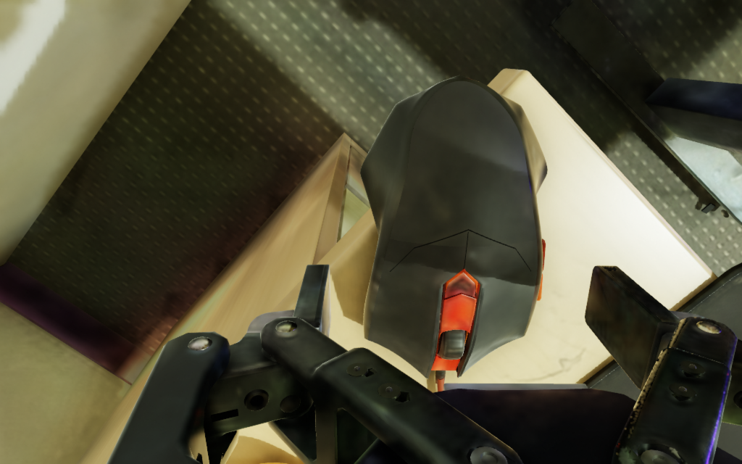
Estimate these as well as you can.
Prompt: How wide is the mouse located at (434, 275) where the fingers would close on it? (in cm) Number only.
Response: 5.6

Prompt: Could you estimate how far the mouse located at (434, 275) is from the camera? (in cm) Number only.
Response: 16.5

